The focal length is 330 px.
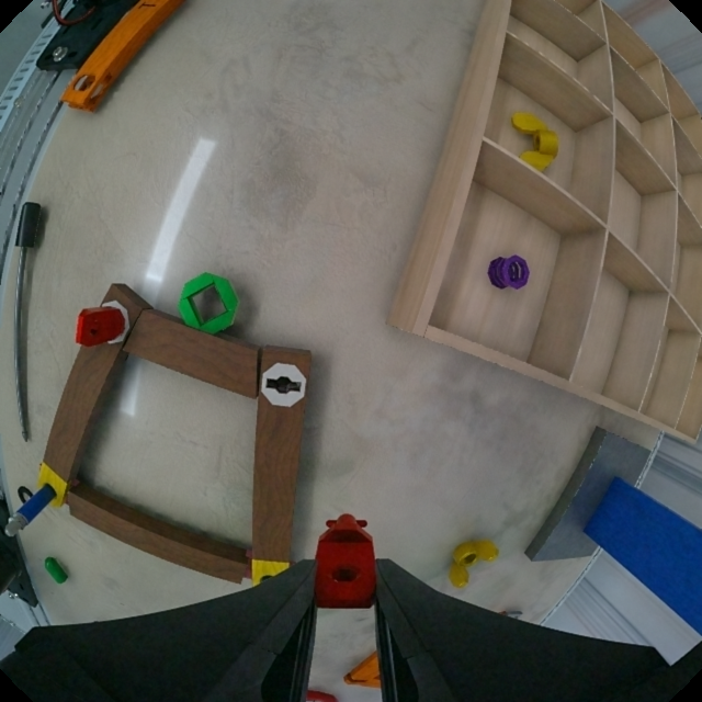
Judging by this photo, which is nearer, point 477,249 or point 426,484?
point 477,249

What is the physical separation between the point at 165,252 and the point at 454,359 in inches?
7.77

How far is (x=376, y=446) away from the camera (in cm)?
21.2

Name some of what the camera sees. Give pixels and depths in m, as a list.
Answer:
- side rail (286,432): 0.175 m
- red block (353,588): 0.069 m
- dark brown wooden structure (227,355): 0.163 m
- stand (582,527): 0.252 m
- wing nut (484,550): 0.225 m

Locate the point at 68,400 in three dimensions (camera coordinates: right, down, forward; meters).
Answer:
(-0.179, 0.032, 0.150)

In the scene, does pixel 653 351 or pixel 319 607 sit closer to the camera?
pixel 319 607

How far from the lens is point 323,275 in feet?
0.616

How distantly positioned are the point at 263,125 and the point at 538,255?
207mm

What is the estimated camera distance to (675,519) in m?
0.158

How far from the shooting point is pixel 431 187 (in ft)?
0.601

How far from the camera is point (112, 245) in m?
0.162

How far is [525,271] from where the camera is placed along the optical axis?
18.3cm

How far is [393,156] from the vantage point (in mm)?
181

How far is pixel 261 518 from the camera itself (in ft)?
0.599

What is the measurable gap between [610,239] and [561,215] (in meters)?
0.042

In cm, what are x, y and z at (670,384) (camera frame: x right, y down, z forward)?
(35.0, 3.7, 23.3)

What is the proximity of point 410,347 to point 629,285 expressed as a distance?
0.224m
